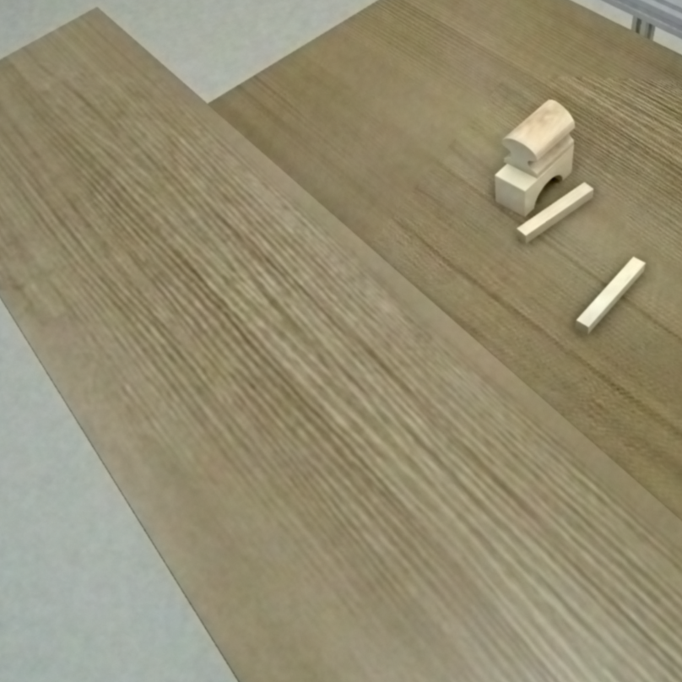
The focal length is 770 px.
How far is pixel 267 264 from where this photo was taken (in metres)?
0.436

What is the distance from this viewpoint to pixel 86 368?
1.372 feet

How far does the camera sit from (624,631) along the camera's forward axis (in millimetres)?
298

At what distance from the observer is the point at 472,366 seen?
0.375 meters

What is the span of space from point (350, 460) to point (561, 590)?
0.108m

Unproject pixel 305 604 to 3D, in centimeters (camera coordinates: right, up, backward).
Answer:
(-1.5, -11.1, -32.7)

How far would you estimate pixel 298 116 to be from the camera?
27.84 inches

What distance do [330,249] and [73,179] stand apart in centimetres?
19.1

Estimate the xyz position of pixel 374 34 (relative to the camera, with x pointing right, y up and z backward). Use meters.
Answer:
(0.033, 0.304, -0.755)

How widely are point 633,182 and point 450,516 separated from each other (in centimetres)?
37.2

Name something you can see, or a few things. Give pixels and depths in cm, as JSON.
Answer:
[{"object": "wooden arch", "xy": [516, 182], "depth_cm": 57.4}, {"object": "wooden round-topped block", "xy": [530, 137], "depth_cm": 55.6}]

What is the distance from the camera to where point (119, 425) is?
0.394 meters

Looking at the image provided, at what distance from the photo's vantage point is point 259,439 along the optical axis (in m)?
0.375

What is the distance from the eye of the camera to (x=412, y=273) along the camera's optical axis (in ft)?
1.910

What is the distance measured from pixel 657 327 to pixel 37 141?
444 millimetres

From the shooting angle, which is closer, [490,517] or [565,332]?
[490,517]

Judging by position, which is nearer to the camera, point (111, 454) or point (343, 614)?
point (343, 614)

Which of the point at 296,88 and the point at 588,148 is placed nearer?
the point at 588,148
